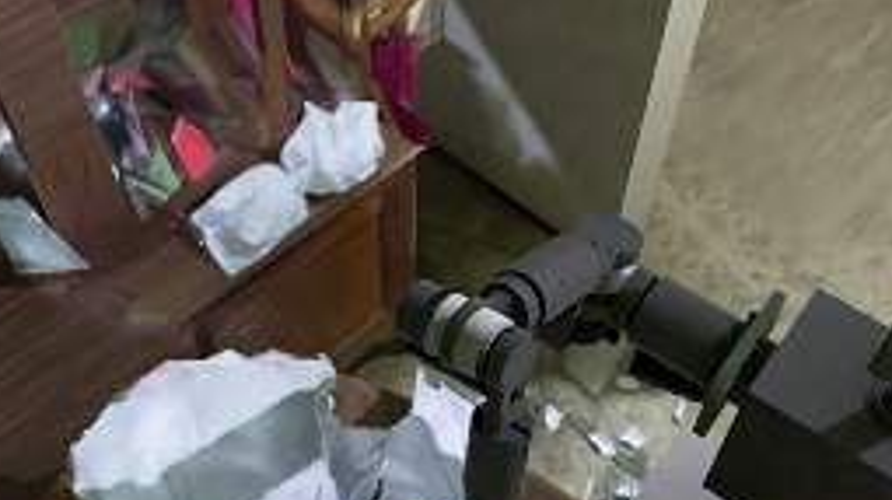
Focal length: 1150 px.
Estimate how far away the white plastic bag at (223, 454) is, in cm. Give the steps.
Actual size ≈ 34.4 cm
Endpoints: (77, 498), (338, 421)
Apparent size = sqrt((338 - 77)^2 + (498 - 421)^2) = 272 px
Depth = focal length * actual size / apparent size = 1150 * 34.4 / 272 = 145.4 cm
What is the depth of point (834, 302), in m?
1.301
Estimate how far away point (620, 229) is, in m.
1.389
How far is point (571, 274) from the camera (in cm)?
125.7
